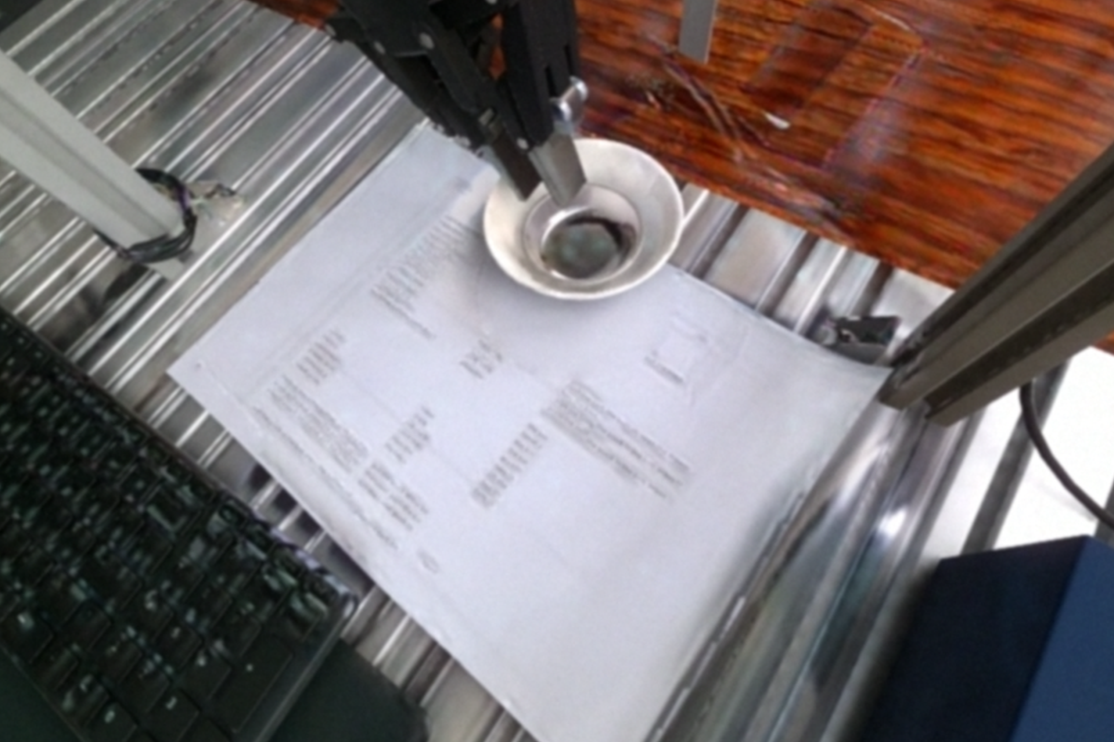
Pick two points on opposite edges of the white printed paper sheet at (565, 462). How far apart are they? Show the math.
Actual size: about 30.2 cm
Opposite edges: (267, 274), (756, 582)
Size in pixels = sqrt((756 - 267)^2 + (582 - 274)^2) = 578 px
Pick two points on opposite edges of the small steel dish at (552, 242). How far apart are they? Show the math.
Actual size: about 6.4 cm
Opposite edges: (524, 252), (642, 218)
Size in pixels = sqrt((642 - 524)^2 + (252 - 218)^2) = 123 px
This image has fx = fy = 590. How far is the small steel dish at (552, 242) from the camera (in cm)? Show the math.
Depth = focal length * actual size / size in pixels = 590 * 6.4 / 123 = 30.7 cm
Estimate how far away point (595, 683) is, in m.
0.241
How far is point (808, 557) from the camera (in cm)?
25.4
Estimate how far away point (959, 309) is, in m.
0.231
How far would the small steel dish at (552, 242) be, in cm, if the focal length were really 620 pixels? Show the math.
Depth = focal length * actual size / size in pixels = 620 * 6.4 / 123 = 32.3 cm
